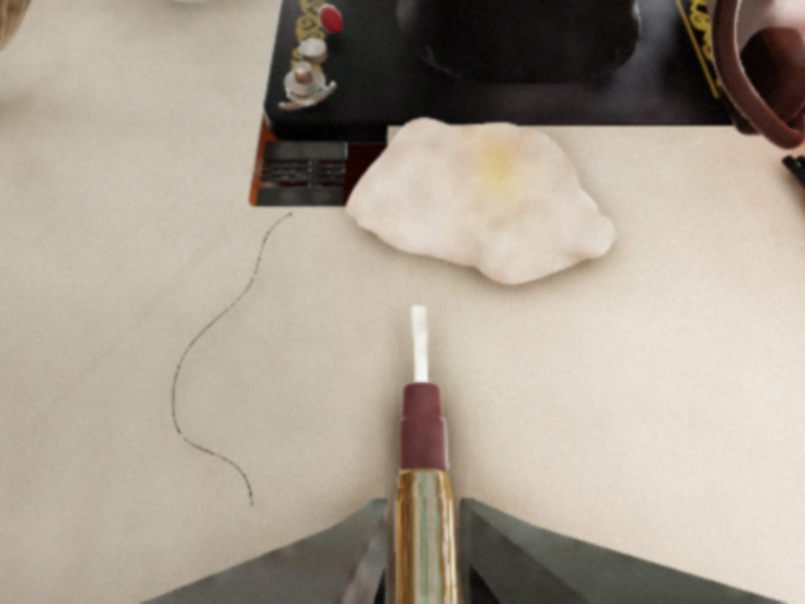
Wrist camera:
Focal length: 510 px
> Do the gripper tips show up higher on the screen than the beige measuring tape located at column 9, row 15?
No.
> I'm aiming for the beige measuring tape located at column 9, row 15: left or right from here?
That's left.
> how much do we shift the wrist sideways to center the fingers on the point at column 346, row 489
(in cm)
It comes to 1.8 cm left.
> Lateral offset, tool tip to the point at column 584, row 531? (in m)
0.037 m right, roughly.
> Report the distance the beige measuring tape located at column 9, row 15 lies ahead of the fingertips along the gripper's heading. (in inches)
The beige measuring tape located at column 9, row 15: 2.3 in.
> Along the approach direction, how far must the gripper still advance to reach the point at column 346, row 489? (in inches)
Around 0.4 in to go.
